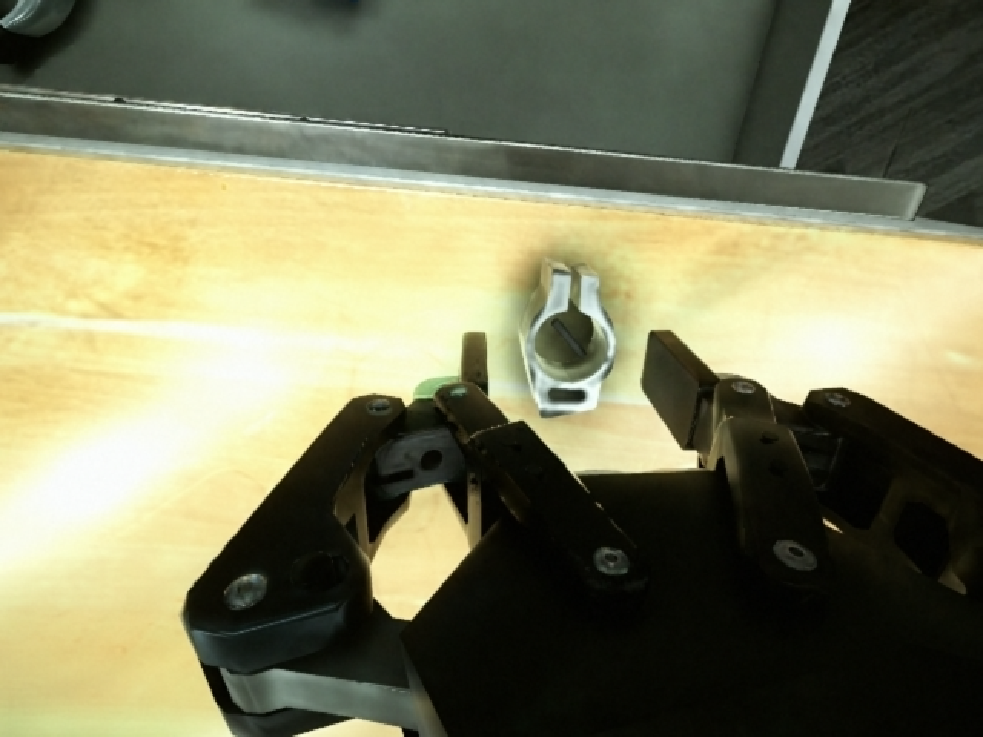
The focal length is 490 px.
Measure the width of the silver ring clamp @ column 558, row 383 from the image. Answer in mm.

Approx. 31mm.

